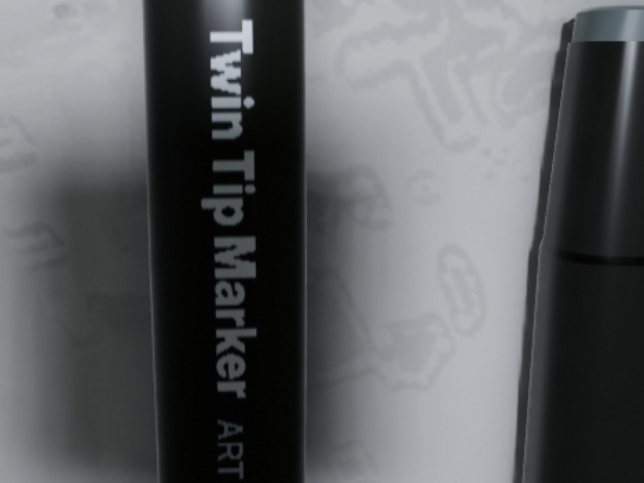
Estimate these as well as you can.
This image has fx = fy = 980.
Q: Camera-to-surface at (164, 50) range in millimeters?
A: Estimated at 85 millimetres.
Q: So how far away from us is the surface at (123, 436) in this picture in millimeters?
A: That's 115 millimetres.
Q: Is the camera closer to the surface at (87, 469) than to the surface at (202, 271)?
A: nope
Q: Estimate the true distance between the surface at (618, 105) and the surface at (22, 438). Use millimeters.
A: Best guess: 76 millimetres.
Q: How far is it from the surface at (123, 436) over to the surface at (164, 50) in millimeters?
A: They're about 51 millimetres apart.
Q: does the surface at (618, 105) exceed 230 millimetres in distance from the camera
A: nope
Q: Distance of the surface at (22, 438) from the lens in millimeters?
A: Estimated at 114 millimetres.
